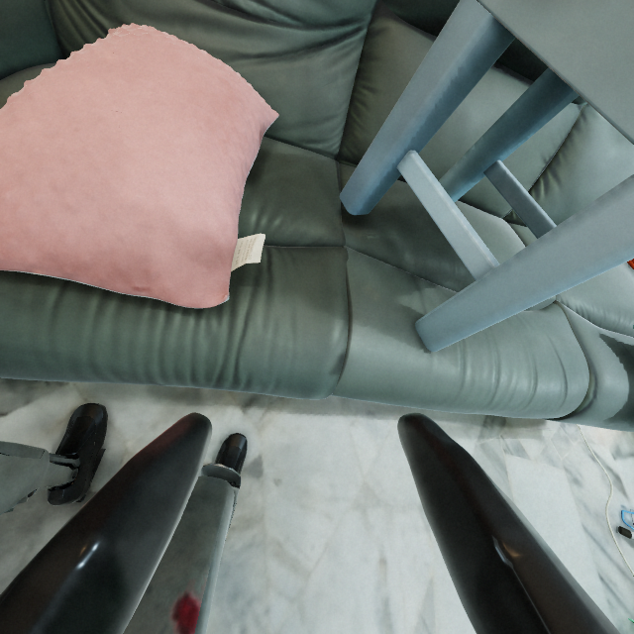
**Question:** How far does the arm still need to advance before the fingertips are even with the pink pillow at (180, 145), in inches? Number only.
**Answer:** 8.2

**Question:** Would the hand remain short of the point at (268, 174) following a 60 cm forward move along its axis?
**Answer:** no

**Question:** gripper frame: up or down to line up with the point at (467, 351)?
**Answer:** down

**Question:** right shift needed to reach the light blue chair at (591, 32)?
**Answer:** yes

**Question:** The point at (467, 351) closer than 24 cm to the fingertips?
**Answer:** no

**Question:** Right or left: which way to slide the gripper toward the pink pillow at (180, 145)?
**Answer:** left

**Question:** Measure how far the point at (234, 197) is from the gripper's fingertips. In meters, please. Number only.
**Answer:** 0.285

